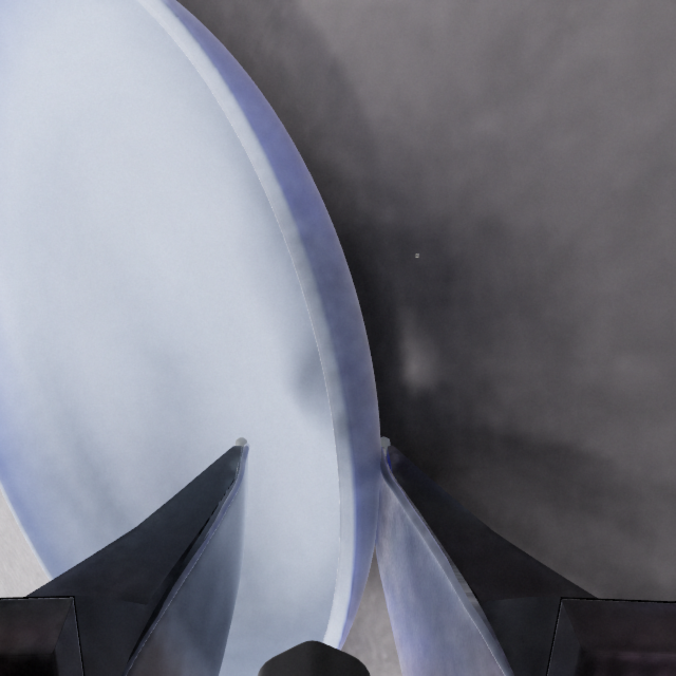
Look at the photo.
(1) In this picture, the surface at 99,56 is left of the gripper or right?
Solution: left
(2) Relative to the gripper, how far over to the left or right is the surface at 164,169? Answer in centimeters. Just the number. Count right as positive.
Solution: -3.5
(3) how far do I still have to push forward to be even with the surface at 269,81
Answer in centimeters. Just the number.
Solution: 3.1
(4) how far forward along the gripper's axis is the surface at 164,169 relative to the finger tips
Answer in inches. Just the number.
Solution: 2.1
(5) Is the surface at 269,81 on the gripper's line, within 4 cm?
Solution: No.
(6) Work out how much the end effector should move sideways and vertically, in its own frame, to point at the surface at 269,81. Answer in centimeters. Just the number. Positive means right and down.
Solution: (-0.7, -7.2)
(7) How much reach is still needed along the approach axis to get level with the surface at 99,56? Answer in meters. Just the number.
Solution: 0.069
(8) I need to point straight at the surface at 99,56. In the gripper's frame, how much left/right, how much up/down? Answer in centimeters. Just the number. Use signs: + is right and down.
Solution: (-5.2, -7.7)
